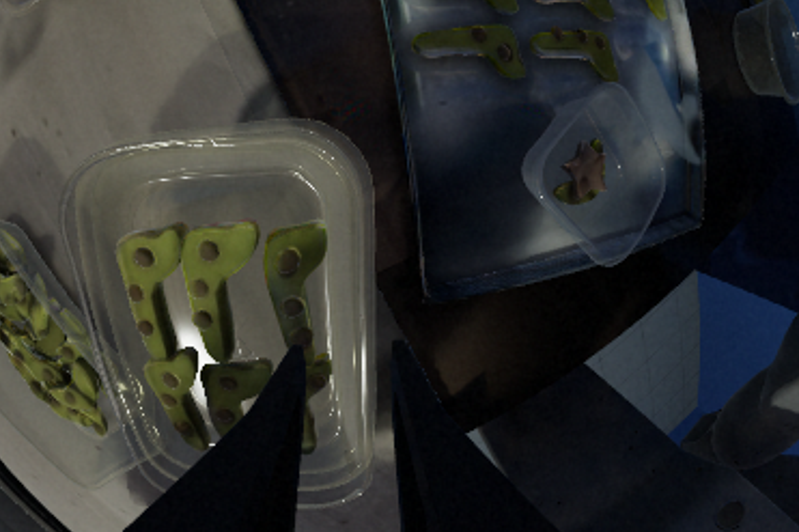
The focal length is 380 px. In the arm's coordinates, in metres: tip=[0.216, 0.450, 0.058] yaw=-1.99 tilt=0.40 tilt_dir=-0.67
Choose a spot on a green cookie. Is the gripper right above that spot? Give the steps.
Green cookie: pixel (283, 285)
Where the gripper would land: (338, 287)
Gap right in the image ~ -0.024 m
Gap up in the image ~ 0.005 m
Image right, in the arm's axes = (cos(yaw), sin(yaw)) = (cos(-1.99), sin(-1.99)) = (-0.407, -0.913)
Image up, in the arm's axes = (-sin(yaw), cos(yaw)) = (0.913, -0.407)
Move = gap right * image right + gap up * image up = -0.024 * (-0.407, -0.913) + 0.005 * (0.913, -0.407) = (0.014, 0.020) m
New position = tip + move = (0.216, 0.450) + (0.014, 0.020) = (0.230, 0.470) m
Length of the move = sqrt(0.014**2 + 0.020**2) = 0.024 m
Lined up (within 0.02 m)? 0.024 >= 0.02, so no
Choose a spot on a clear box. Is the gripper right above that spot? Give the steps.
Clear box: pixel (169, 171)
Where the gripper would land: (338, 287)
Gap right in the image ~ -0.074 m
Gap up in the image ~ 0.053 m
Image right, in the arm's axes = (cos(yaw), sin(yaw)) = (cos(-1.99), sin(-1.99)) = (-0.407, -0.913)
Image up, in the arm's axes = (-sin(yaw), cos(yaw)) = (0.913, -0.407)
Move = gap right * image right + gap up * image up = -0.074 * (-0.407, -0.913) + 0.053 * (0.913, -0.407) = (0.079, 0.046) m
New position = tip + move = (0.216, 0.450) + (0.079, 0.046) = (0.295, 0.496) m
Length of the move = sqrt(0.079**2 + 0.046**2) = 0.091 m
Lined up (within 0.02 m)? 0.091 >= 0.02, so no
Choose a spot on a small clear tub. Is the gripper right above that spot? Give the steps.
Small clear tub: pixel (632, 151)
Where the gripper would land: (338, 287)
Gap right in the image ~ 0.195 m
Gap up in the image ~ 0.064 m
Image right, in the arm's axes = (cos(yaw), sin(yaw)) = (cos(-1.99), sin(-1.99)) = (-0.407, -0.913)
Image up, in the arm's axes = (-sin(yaw), cos(yaw)) = (0.913, -0.407)
Move = gap right * image right + gap up * image up = 0.195 * (-0.407, -0.913) + 0.064 * (0.913, -0.407) = (-0.021, -0.204) m
New position = tip + move = (0.216, 0.450) + (-0.021, -0.204) = (0.195, 0.246) m
Length of the move = sqrt((-0.021)**2 + (-0.204)**2) = 0.205 m
Lined up (within 0.02 m)? 0.205 >= 0.02, so no
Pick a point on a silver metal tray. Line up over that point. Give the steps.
Silver metal tray: pixel (474, 154)
Where the gripper would land: (338, 287)
Gap right in the image ~ 0.084 m
Gap up in the image ~ 0.058 m
Image right, in the arm's axes = (cos(yaw), sin(yaw)) = (cos(-1.99), sin(-1.99)) = (-0.407, -0.913)
Image up, in the arm's axes = (-sin(yaw), cos(yaw)) = (0.913, -0.407)
Move = gap right * image right + gap up * image up = 0.084 * (-0.407, -0.913) + 0.058 * (0.913, -0.407) = (0.019, -0.100) m
New position = tip + move = (0.216, 0.450) + (0.019, -0.100) = (0.235, 0.350) m
Length of the move = sqrt(0.019**2 + (-0.100)**2) = 0.102 m
Lined up already (within 0.02 m)? 0.102 >= 0.02, so no
